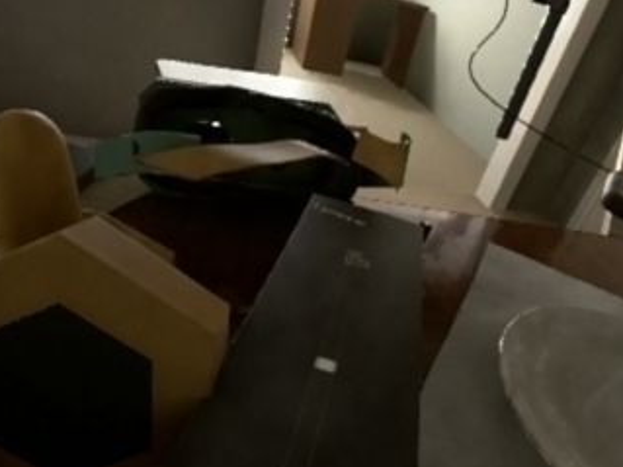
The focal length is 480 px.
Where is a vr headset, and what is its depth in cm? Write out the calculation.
Pixel: (297, 157)
Opposite edges: (130, 133), (406, 162)
Apparent span = √((406 - 130)² + (162 - 133)²) = 278 px
Real span ≈ 17.5 cm
Depth = focal length · real span / apparent span = 480 · 17.5 / 278 = 30.2 cm
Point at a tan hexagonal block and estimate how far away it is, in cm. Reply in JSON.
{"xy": [49, 382], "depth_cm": 16.9}
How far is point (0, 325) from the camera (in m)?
0.163
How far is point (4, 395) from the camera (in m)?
0.171
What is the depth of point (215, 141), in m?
0.394
